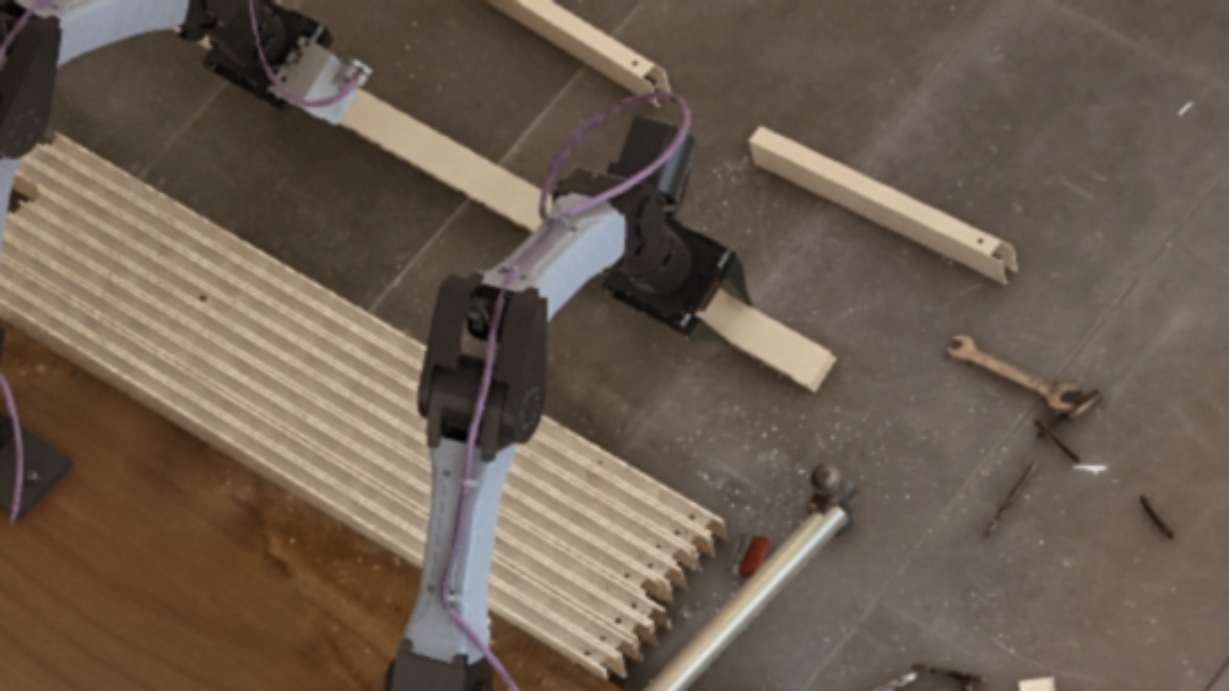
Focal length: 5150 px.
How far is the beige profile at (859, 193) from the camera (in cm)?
492.4
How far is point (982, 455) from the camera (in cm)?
458.5
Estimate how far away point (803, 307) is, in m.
4.712
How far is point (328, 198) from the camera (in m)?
4.895
